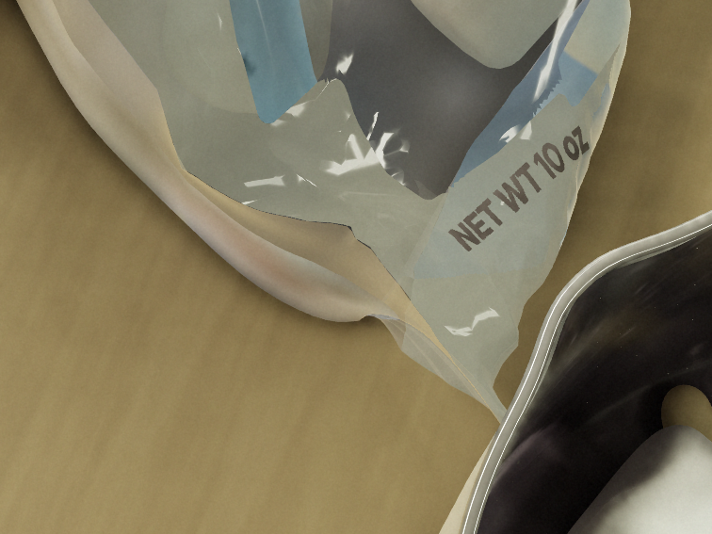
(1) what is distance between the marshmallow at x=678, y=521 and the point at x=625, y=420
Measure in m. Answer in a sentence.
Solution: Between the marshmallow at x=678, y=521 and the point at x=625, y=420, the distance is 0.040 metres.
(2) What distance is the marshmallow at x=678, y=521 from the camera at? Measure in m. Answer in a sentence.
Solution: The marshmallow at x=678, y=521 appears at a camera distance of 0.532 metres.
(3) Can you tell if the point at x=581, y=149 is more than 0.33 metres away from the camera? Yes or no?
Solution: Yes.
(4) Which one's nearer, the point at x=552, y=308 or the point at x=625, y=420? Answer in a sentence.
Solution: Between the point at x=625, y=420 and the point at x=552, y=308, the nearer to the camera turns out to be the point at x=552, y=308.
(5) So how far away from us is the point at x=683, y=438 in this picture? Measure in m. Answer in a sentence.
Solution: Along the camera's viewing axis, the point at x=683, y=438 is 0.543 metres out.
